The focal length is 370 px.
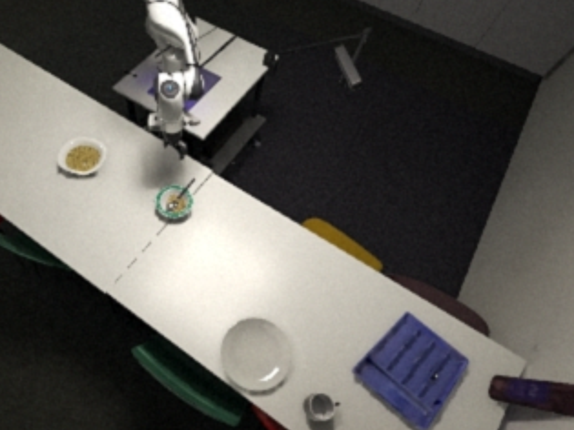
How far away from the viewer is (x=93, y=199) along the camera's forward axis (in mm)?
1519

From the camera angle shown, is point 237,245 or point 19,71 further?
point 19,71

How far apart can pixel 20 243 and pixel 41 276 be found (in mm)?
468

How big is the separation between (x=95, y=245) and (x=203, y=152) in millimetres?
1044

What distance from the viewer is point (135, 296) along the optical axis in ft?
4.435

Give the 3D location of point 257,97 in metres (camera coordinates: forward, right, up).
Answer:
(2.407, -0.198, 0.748)

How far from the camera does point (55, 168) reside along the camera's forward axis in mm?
1554

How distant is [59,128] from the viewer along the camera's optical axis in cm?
166.8

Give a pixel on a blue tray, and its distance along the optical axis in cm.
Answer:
[399, 372], 145.0 cm

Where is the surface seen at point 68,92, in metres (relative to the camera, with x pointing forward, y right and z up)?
(1.794, -1.150, 0.655)

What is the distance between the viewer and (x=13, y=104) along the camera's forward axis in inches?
66.18

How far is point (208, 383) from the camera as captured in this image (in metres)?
1.524

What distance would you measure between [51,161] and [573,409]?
2.168 metres

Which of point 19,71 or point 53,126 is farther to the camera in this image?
point 19,71

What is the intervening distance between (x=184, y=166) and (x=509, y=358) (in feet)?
5.094

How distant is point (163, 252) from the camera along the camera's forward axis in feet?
4.825

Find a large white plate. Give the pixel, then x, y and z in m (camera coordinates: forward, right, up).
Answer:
(243,348), at (1.347, -0.165, -0.506)

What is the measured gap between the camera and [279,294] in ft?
4.914

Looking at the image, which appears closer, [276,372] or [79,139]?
[276,372]
